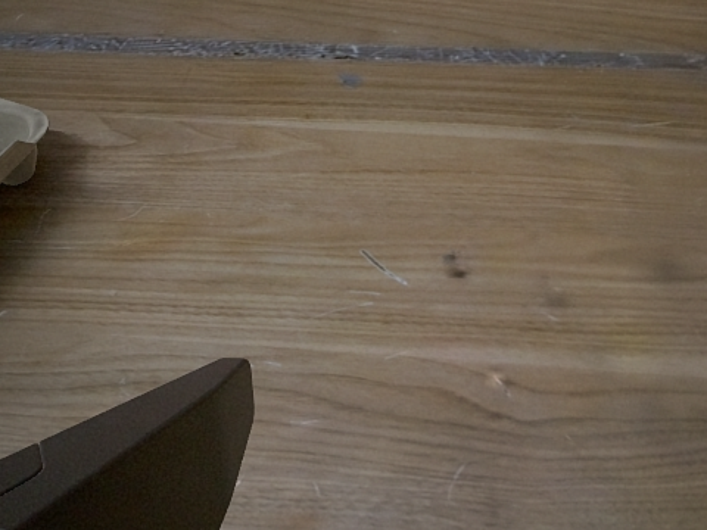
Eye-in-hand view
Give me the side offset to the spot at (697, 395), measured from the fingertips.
125 millimetres right.
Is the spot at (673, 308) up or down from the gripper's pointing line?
Down.
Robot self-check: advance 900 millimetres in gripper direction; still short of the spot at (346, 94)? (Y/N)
N.
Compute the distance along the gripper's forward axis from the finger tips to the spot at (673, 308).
292 millimetres.
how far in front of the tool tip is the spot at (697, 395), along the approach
248 millimetres.
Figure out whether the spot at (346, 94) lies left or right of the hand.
Left.
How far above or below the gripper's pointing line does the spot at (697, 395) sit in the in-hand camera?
142 millimetres down.
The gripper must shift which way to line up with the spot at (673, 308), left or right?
Right.
